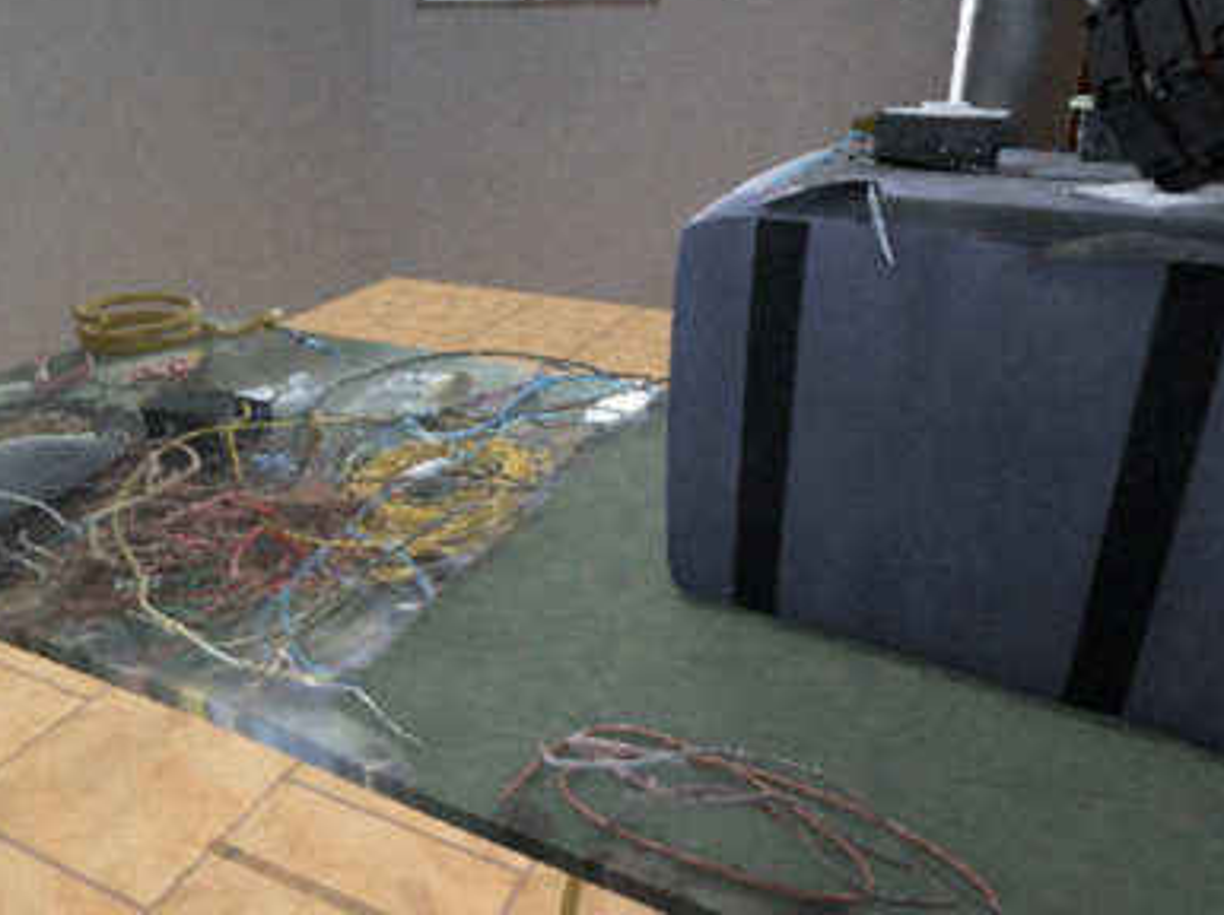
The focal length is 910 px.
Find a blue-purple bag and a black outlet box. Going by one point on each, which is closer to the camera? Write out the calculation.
Blue-purple bag: at (1018, 433), depth ~ 63.1 cm
Black outlet box: at (926, 138), depth ~ 77.3 cm
Depths: 63.1 < 77.3
Closer to the camera: blue-purple bag
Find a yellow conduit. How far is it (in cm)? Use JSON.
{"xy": [96, 341], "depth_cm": 143.2}
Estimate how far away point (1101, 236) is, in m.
0.563
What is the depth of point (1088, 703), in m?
0.680
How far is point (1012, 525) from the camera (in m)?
0.655
